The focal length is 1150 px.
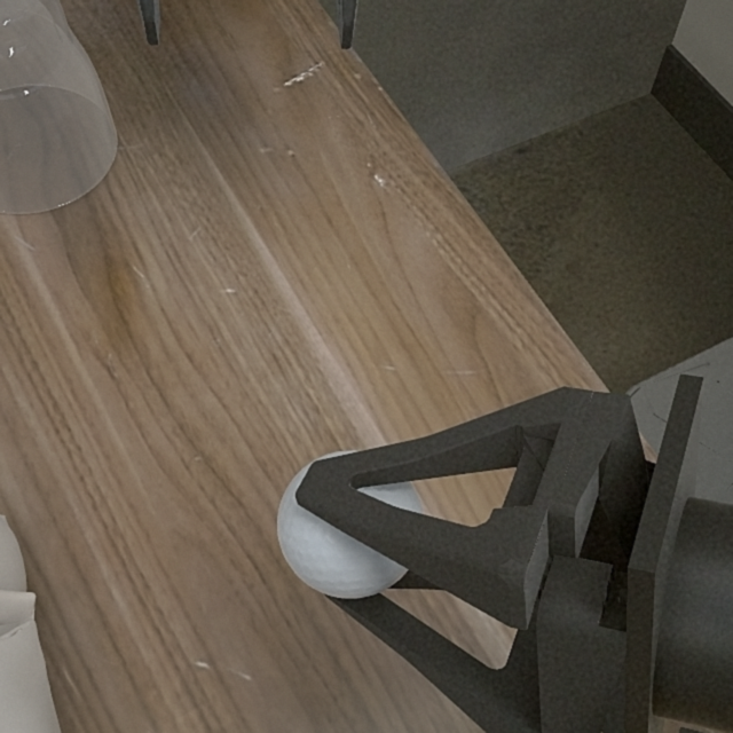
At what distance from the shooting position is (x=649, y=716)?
282 mm

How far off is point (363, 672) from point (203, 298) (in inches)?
7.88

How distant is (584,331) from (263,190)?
1090 mm

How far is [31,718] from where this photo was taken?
0.414 m

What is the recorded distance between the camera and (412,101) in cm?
160.2

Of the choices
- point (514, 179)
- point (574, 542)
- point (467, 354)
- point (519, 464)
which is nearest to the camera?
point (574, 542)

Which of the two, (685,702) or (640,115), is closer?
(685,702)

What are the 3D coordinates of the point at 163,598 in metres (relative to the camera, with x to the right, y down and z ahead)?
(-0.085, 0.097, 0.478)

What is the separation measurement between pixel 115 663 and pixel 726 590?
0.906ft

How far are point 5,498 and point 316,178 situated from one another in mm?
231

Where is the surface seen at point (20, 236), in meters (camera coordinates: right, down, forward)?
(-0.174, -0.065, 0.575)

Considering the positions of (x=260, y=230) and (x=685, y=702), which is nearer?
(x=685, y=702)

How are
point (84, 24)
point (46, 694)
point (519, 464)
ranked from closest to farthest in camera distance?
point (519, 464) < point (46, 694) < point (84, 24)

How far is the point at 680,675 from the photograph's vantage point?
273mm

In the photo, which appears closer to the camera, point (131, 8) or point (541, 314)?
point (541, 314)

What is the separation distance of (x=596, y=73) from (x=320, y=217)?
1.292 metres

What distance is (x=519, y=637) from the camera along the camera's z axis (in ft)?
1.068

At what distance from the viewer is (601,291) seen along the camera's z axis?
166.6 centimetres

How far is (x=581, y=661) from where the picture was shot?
0.277 meters

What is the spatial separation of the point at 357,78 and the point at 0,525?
0.325m

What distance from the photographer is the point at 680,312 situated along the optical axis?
1.653m

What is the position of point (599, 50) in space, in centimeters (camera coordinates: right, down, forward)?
(35.1, -47.5, 172.7)

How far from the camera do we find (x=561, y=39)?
1.659 metres
